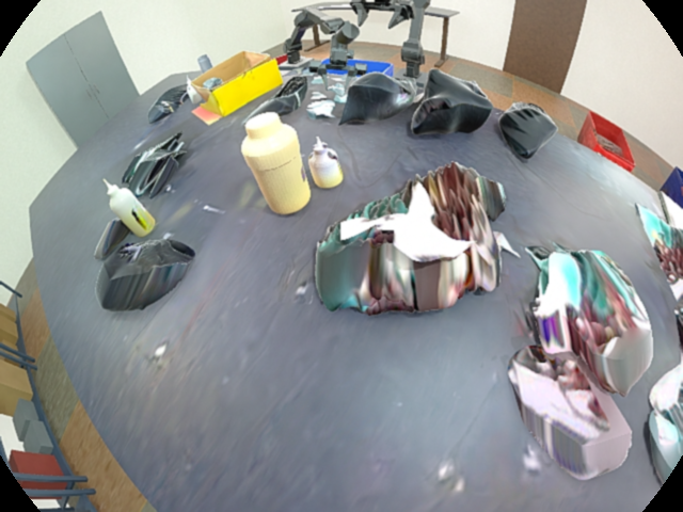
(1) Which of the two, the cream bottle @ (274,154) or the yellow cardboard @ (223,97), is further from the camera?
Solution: the yellow cardboard
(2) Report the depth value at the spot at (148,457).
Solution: 12.3 inches
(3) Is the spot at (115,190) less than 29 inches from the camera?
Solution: yep
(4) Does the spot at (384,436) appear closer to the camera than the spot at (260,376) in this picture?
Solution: yep
